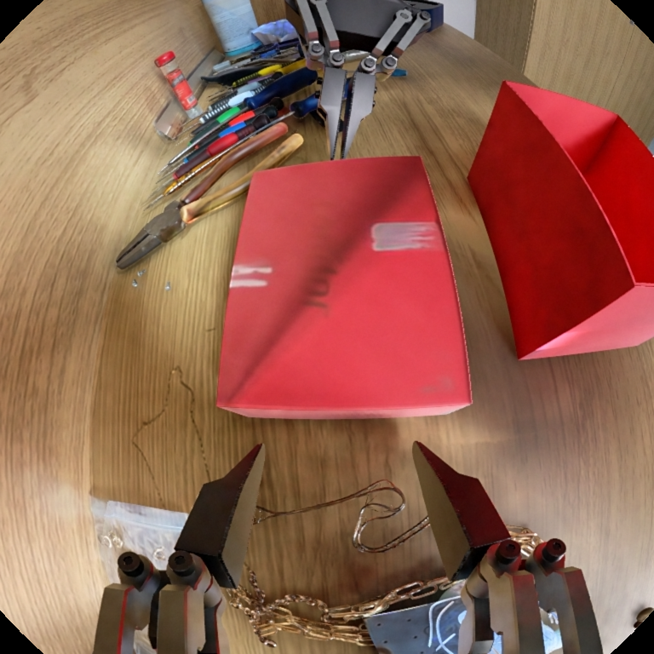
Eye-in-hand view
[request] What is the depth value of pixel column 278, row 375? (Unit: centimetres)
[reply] 10.8
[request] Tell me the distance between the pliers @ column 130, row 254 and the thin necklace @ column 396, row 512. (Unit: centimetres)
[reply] 23.9
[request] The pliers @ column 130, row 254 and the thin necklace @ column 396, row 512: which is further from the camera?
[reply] pliers
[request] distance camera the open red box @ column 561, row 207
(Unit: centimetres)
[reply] 8.5
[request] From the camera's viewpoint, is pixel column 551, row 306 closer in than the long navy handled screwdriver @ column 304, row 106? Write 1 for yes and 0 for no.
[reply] 1
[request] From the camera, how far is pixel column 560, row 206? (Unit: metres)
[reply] 0.086
